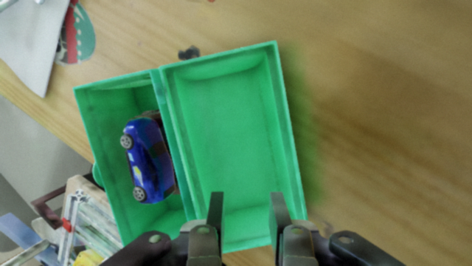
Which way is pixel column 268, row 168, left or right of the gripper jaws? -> right
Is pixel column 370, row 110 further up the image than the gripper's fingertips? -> yes
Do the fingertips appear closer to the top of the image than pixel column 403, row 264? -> yes
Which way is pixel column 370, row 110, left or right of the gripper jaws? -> right
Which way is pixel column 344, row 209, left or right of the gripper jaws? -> right
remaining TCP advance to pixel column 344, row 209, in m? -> 0.052 m
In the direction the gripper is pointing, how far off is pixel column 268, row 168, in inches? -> 2.9 in
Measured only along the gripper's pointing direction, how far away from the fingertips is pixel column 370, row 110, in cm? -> 4.7 cm
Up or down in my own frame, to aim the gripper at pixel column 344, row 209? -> down
